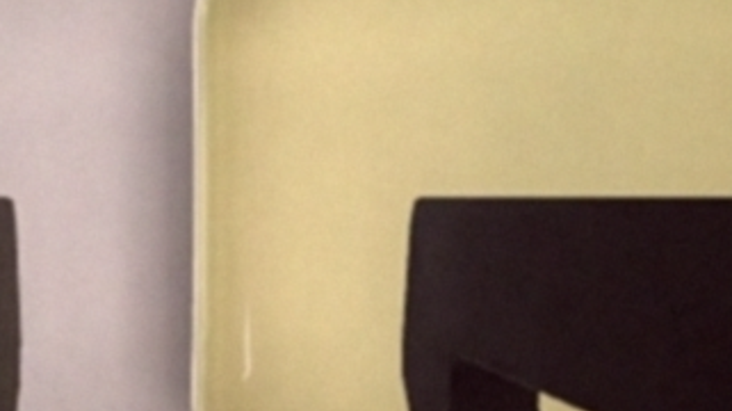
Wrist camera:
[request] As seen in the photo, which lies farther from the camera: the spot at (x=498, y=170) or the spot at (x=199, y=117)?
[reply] That's the spot at (x=498, y=170).
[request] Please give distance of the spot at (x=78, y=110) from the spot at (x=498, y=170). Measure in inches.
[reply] Somewhere around 2.2 inches.
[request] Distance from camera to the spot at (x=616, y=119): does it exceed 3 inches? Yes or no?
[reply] Yes
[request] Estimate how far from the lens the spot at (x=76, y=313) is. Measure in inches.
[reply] It's roughly 6.3 inches from the lens.
